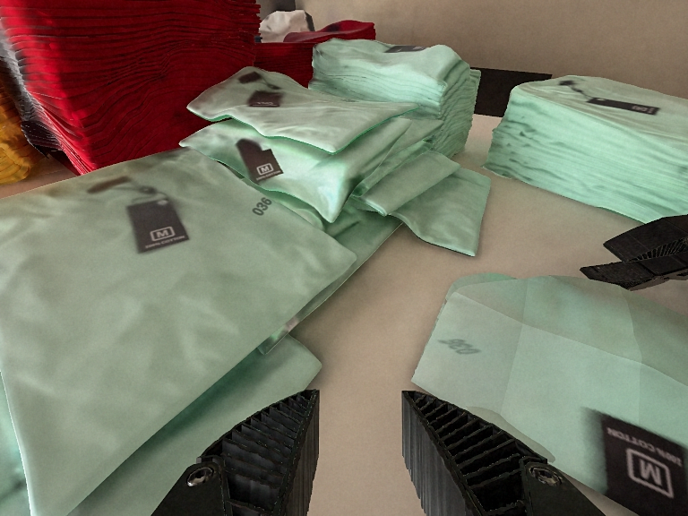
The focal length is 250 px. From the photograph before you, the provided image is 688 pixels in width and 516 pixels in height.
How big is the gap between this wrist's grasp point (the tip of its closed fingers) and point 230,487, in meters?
0.056

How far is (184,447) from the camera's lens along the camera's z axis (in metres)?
0.172

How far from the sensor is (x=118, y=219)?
0.289 m

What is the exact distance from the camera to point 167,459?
16.6cm

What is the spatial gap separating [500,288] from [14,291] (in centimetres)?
45.2

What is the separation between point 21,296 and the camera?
21.1cm

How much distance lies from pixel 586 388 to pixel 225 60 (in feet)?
2.420

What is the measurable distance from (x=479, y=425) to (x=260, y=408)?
0.560ft

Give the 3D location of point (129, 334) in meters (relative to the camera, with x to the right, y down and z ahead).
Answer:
(-0.171, 0.061, 0.199)

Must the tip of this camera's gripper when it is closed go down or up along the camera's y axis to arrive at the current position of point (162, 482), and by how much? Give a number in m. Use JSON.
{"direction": "down", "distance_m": 0.075}

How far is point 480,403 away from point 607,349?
0.118 meters

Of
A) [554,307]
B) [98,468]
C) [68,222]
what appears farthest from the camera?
[68,222]

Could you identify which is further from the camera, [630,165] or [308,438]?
[630,165]

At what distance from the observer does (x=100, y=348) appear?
190mm

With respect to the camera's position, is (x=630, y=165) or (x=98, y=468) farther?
(x=630, y=165)

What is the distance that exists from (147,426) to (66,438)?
1.69 inches

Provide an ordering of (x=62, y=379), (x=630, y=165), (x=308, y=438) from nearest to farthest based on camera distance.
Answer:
1. (x=308, y=438)
2. (x=62, y=379)
3. (x=630, y=165)

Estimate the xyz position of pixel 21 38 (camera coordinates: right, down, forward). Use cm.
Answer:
(-45.0, -30.6, 34.8)

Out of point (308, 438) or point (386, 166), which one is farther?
point (386, 166)

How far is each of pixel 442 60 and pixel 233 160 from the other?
1.500ft

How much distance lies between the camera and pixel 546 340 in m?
0.221

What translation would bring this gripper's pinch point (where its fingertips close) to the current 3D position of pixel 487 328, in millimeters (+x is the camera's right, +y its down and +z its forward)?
(129, -1, 133)

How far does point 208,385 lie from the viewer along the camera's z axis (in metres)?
0.183

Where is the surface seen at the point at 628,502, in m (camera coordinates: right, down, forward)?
(0.180, 0.155, 0.158)

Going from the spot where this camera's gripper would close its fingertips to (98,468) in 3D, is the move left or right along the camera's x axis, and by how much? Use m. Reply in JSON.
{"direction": "left", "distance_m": 0.149}

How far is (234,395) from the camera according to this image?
200 mm

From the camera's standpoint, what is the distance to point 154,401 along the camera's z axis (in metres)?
0.170
